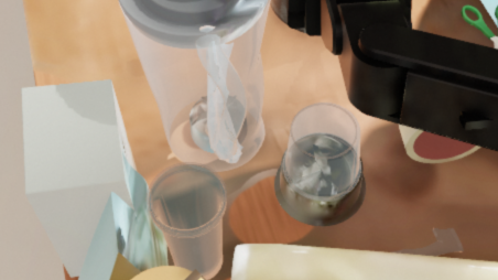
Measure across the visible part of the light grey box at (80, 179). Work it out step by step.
Physical size: about 16.3 cm
Endpoints: (71, 82), (88, 250)
Size in pixels = sqrt((88 - 71)^2 + (250 - 82)^2) = 169 px
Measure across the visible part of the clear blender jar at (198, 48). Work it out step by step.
Physical size: about 12.5 cm
Endpoints: (143, 68), (265, 25)
Size in pixels = sqrt((265 - 143)^2 + (68 - 25)^2) = 129 px
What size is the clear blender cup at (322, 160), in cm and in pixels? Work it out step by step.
Physical size: about 10.1 cm
Endpoints: (322, 102), (322, 200)
Size in pixels = 200 - 102 = 98 px
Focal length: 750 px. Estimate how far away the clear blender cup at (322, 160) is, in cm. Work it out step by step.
Depth = focal length * physical size / size in pixels = 750 * 10.1 / 98 = 77.3 cm
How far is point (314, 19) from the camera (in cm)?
79.5
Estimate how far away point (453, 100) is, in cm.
62.9
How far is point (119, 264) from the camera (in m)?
0.671
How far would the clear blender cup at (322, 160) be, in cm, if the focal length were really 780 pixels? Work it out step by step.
Depth = focal length * physical size / size in pixels = 780 * 10.1 / 98 = 80.4 cm
